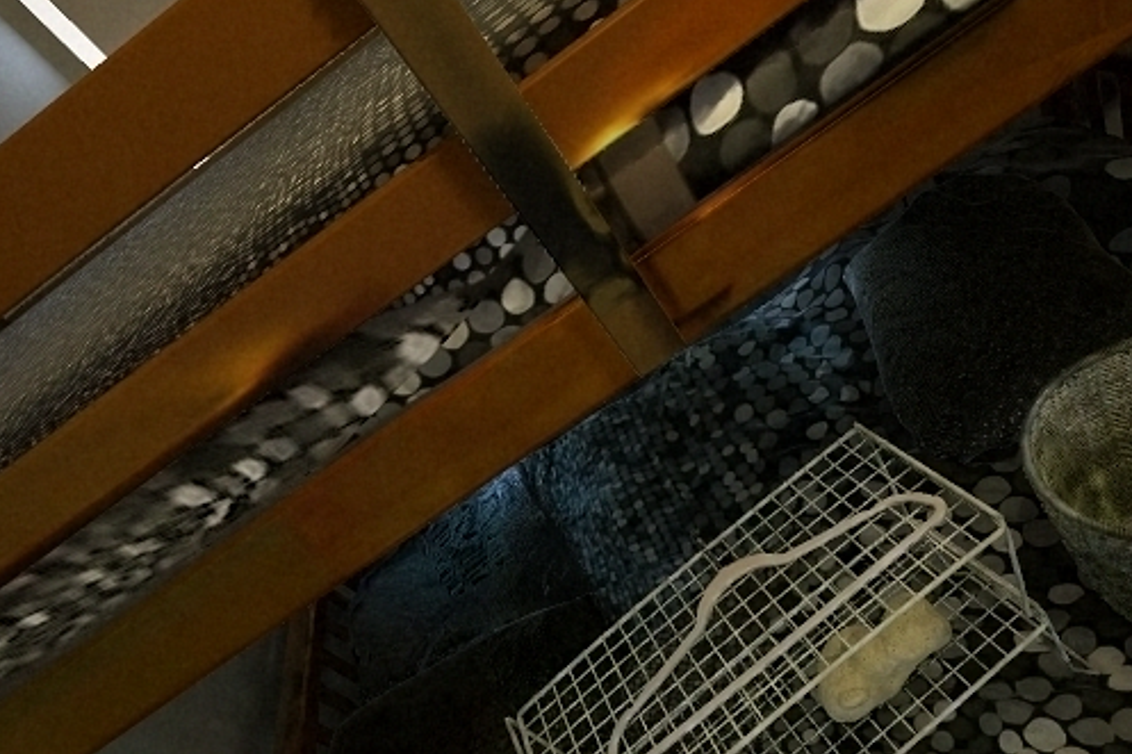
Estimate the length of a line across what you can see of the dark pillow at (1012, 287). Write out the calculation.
Physical span ~ 40.7 cm
Edge pixels: (881, 375), (1092, 234)
Span in pixels = sqrt((1092 - 881)**2 + (375 - 234)**2) = 254 px
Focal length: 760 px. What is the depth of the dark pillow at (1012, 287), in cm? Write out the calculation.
Depth = focal length * physical span / span in pixels = 760 * 40.7 / 254 = 121.8 cm
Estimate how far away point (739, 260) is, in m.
0.66
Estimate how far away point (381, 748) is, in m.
1.26
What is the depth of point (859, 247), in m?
1.67
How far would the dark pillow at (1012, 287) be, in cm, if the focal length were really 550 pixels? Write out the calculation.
Depth = focal length * physical span / span in pixels = 550 * 40.7 / 254 = 88.1 cm
